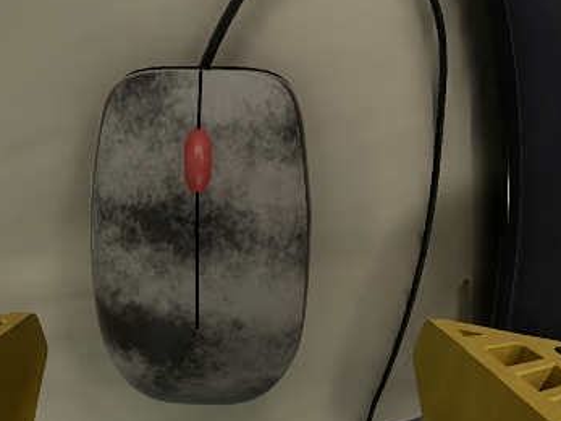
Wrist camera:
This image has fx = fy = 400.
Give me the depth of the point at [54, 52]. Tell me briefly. Approximately 0.094 m.
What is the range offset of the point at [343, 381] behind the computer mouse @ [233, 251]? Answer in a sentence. It's 0.067 m deeper.
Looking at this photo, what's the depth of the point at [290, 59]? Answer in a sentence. Its depth is about 0.106 m.
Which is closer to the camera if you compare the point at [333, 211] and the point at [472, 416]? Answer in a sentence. The point at [472, 416] is closer to the camera.
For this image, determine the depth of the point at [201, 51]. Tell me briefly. Approximately 0.101 m.
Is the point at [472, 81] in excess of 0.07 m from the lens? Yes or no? yes
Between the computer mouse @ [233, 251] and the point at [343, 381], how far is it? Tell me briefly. About 0.098 m.
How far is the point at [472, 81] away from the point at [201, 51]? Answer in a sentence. They're about 0.085 m apart.
